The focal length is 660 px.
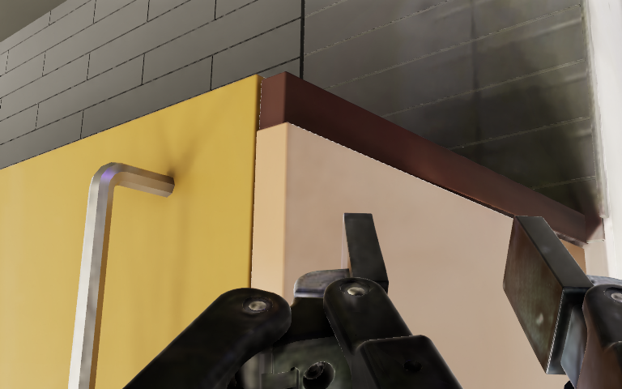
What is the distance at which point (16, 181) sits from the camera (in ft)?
1.30

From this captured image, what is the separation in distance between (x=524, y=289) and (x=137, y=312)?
0.19 meters

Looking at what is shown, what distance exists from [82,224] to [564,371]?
0.855 ft

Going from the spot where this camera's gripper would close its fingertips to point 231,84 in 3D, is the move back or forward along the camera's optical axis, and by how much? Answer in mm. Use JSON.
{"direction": "forward", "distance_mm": 110}

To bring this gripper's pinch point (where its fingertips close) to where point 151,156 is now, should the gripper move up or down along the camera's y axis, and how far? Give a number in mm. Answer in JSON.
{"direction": "up", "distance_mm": 33}

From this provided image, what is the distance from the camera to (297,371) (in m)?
0.12

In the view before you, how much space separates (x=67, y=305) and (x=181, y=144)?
106 mm

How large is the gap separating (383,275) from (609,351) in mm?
46

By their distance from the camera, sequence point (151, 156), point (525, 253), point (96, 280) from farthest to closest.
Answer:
1. point (151, 156)
2. point (96, 280)
3. point (525, 253)

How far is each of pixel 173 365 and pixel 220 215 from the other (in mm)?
169

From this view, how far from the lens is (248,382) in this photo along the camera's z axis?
0.12 meters

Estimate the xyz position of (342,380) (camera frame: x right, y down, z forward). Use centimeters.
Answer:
(0.6, 3.5, 12.4)

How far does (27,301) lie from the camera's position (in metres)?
0.36

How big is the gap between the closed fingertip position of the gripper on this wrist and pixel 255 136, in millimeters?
115

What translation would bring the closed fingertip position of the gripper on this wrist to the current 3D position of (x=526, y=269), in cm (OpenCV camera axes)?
(1.8, 0.3, -1.6)

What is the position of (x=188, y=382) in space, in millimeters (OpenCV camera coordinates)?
(-18, 28, 97)

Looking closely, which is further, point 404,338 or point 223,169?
point 223,169

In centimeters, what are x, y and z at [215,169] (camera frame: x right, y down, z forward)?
(-4.0, -1.0, 27.6)

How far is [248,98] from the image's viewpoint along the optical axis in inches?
10.71

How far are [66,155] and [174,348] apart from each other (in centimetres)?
28.5

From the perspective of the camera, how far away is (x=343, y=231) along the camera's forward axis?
16.1 cm

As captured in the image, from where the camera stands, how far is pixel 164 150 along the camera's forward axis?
0.30m

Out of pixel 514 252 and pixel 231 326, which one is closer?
pixel 231 326

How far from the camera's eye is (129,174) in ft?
0.90

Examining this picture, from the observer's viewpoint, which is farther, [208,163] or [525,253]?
[208,163]

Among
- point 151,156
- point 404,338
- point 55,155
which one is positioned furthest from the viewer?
point 55,155

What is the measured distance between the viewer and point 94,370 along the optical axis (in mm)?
250
